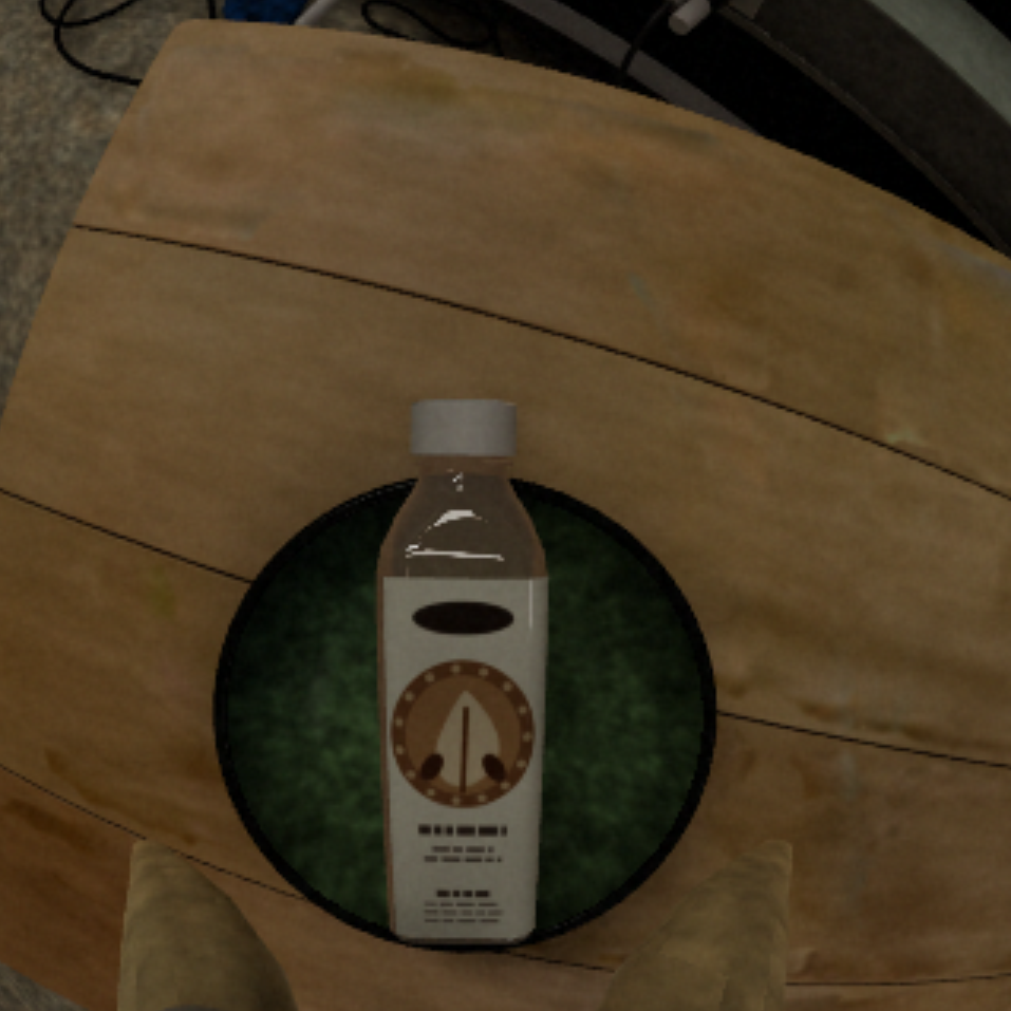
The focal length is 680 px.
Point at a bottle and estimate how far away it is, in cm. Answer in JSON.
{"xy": [432, 568], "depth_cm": 21.2}
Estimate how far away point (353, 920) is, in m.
0.244
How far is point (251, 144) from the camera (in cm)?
31.5
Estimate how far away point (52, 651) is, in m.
0.299
